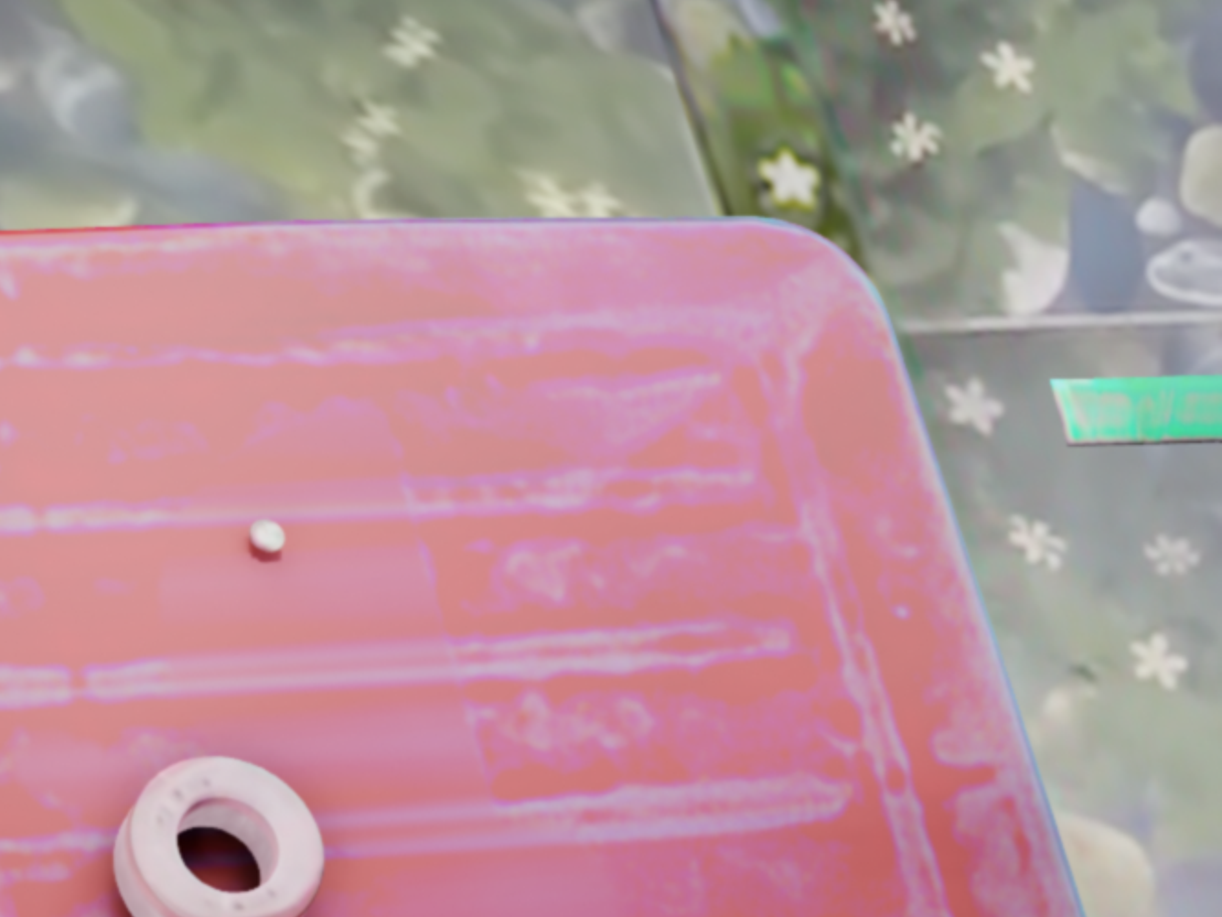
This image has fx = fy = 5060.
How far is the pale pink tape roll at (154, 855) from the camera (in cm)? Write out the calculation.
Physical span ≈ 4.2 cm
Opposite edges: (134, 803), (303, 916)
Span in the image = √((303 − 134)² + (916 − 803)²) = 203 px
Distance = focal length × physical span / span in the image = 5060 × 4.2 / 203 = 104.7 cm
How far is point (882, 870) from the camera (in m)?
1.117
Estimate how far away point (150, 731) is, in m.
1.078
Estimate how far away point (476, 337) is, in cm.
115.7
